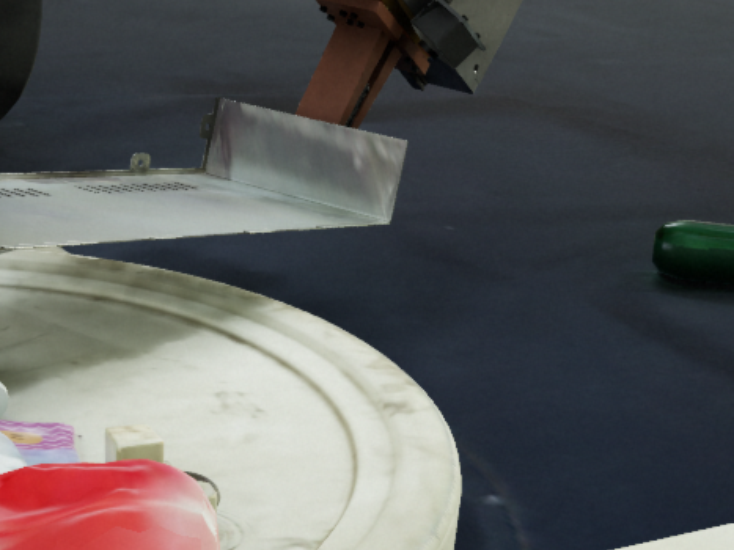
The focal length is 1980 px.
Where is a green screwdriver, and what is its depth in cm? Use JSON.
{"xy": [708, 252], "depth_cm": 100.8}
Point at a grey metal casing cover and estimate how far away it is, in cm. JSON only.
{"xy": [289, 164], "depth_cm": 95.7}
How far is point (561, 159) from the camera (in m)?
1.245
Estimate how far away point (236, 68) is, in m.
1.471
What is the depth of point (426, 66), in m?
0.984
